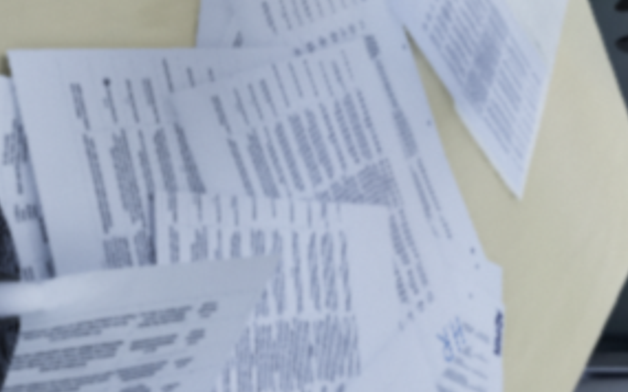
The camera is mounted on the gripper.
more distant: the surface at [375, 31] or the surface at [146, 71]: surface at [375, 31]
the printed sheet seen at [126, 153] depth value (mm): 345
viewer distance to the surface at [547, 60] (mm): 832
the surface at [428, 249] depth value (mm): 541
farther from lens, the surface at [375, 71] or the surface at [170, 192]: surface at [375, 71]
